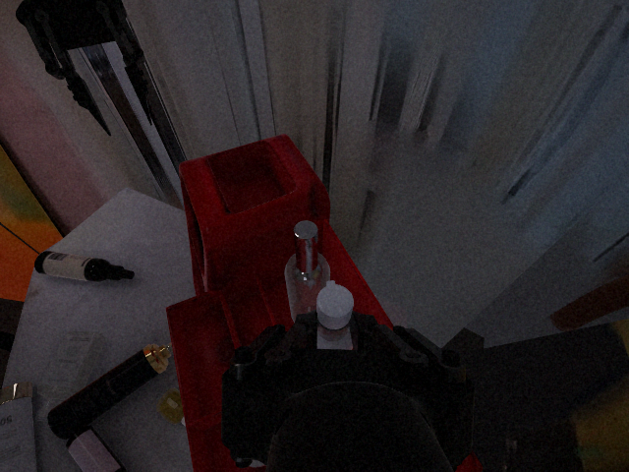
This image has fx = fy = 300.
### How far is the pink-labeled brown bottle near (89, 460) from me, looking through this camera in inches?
about 13.6 in

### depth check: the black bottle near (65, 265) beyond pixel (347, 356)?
yes

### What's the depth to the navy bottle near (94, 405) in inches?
about 14.7 in

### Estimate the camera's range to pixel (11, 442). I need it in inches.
about 14.4 in

